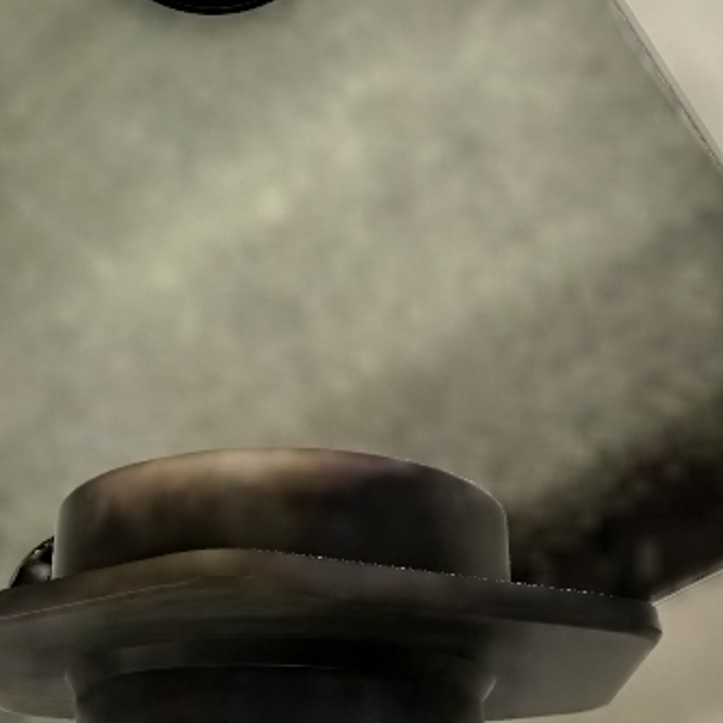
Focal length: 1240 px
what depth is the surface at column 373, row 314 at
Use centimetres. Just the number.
42.8
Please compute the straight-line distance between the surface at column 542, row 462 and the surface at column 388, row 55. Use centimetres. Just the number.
17.7
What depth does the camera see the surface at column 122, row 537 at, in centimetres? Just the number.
15.9
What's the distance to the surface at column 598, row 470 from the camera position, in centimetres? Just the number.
48.3
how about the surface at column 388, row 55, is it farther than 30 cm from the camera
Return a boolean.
True
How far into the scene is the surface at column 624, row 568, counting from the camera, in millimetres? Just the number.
518
